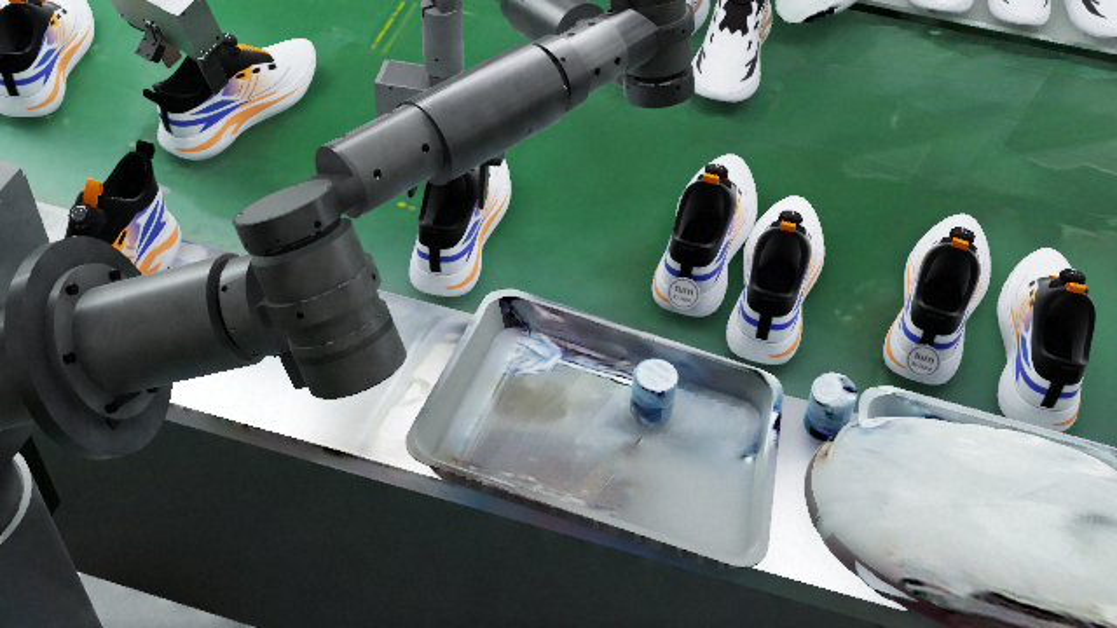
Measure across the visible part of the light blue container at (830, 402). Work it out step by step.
Actual size ~ 7.4 cm
Opposite edges: (818, 439), (840, 375)
Size in the image = sqrt((840 - 818)**2 + (439 - 375)**2) = 68 px
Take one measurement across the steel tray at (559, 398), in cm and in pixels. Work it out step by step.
Actual size ~ 37.3 cm
Opposite edges: (441, 372), (774, 481)
Size in the image = sqrt((774 - 441)**2 + (481 - 372)**2) = 350 px
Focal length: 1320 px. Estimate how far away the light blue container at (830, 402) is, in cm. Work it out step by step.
Depth = focal length * actual size / size in the image = 1320 * 7.4 / 68 = 143.6 cm
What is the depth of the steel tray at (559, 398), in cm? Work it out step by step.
Depth = focal length * actual size / size in the image = 1320 * 37.3 / 350 = 140.7 cm
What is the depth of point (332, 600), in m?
2.118
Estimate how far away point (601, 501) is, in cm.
137.0
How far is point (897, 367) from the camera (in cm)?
153.1
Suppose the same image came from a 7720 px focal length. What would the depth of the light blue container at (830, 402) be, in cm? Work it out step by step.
Depth = focal length * actual size / size in the image = 7720 * 7.4 / 68 = 840.1 cm
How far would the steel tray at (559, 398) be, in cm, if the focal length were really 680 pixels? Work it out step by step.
Depth = focal length * actual size / size in the image = 680 * 37.3 / 350 = 72.5 cm
